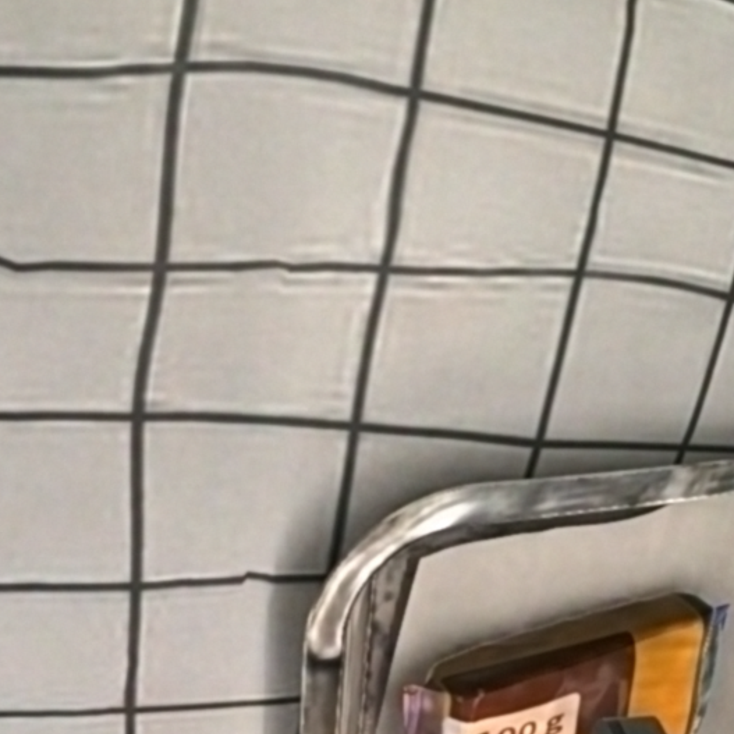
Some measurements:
<question>Which is more close to camera, the spot at (166,520) or the spot at (237,42)?</question>
<answer>spot at (237,42)</answer>
<question>What depth does the camera see the spot at (705,321) at in cm? Just the number.</question>
<answer>22.4</answer>
<question>How far does the spot at (223,372) lie from the point of view of this shot in cm? Just the number.</question>
<answer>18.9</answer>
<question>Tell me how far into the scene the spot at (646,691) sits, measured from the camera. Measure in cm. Just the number.</question>
<answer>23.1</answer>
<question>depth of the spot at (429,708)
Measure in cm. Just the number.</question>
<answer>21.5</answer>
<question>What's the distance to the spot at (436,390) from the camera position in cm? Just the number.</question>
<answer>20.7</answer>
<question>Measure the straight-line distance from the spot at (166,520) to the spot at (237,42). Measure in cm. Just the number.</question>
<answer>10.3</answer>
